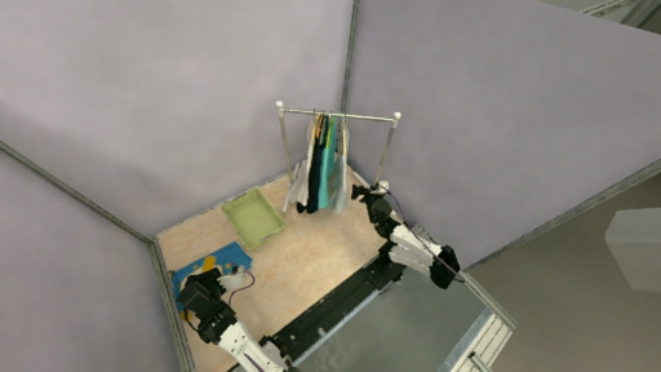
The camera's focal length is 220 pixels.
the green plastic basket located at (253, 222) z-depth: 1169 mm.
the spot at pixel (307, 229) z-depth: 1170 mm.
the spot at pixel (473, 41) z-depth: 669 mm.
